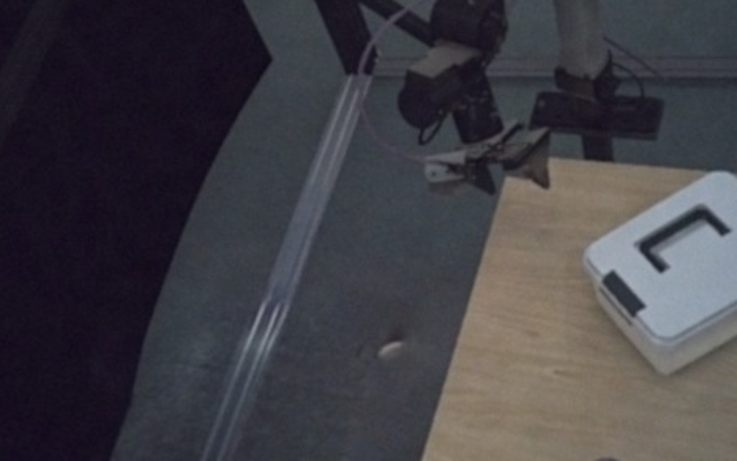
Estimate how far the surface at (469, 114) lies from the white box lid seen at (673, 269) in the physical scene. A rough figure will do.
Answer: 0.4 metres
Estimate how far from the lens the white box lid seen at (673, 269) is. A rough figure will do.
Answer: 1.2 metres
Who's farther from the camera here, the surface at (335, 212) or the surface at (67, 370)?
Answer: The surface at (335, 212)
